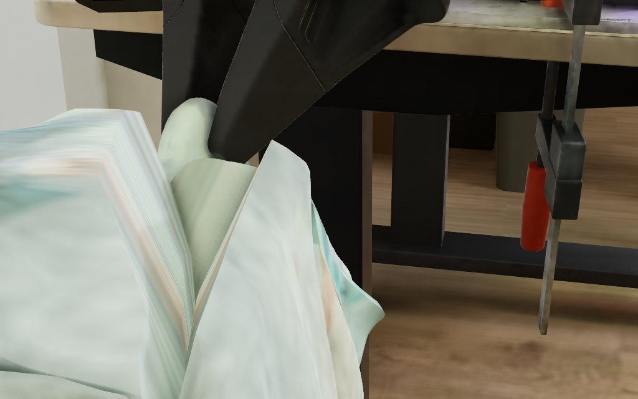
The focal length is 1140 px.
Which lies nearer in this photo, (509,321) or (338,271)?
(338,271)

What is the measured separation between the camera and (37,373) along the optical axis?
0.549 ft

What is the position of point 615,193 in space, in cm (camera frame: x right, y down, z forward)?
(56.2, -1.1, 215.9)

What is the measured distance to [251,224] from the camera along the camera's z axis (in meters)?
0.19

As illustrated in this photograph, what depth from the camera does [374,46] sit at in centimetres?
30.7

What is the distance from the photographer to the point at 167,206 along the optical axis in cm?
22.8

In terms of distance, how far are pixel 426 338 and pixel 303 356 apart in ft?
5.14

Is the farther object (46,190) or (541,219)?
(541,219)

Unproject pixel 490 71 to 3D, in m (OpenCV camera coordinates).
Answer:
(0.125, -0.093, 0.832)

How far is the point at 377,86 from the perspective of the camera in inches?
33.71

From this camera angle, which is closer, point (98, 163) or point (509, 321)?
point (98, 163)

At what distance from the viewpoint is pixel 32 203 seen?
173 millimetres

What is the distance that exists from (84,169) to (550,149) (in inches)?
24.43

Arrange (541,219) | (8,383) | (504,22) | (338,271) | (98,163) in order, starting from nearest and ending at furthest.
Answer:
(8,383) → (98,163) → (338,271) → (504,22) → (541,219)

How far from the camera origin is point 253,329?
182 mm

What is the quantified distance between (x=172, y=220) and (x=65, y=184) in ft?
0.17

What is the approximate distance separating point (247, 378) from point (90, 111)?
0.07m

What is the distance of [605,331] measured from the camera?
175.2 centimetres

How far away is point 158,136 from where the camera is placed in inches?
61.36

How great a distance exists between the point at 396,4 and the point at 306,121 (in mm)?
572

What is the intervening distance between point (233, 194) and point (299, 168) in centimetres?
3.3

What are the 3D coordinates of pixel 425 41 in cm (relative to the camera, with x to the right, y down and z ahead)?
(7.2, -10.7, 77.3)

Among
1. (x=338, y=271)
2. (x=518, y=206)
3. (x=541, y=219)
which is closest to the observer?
(x=338, y=271)
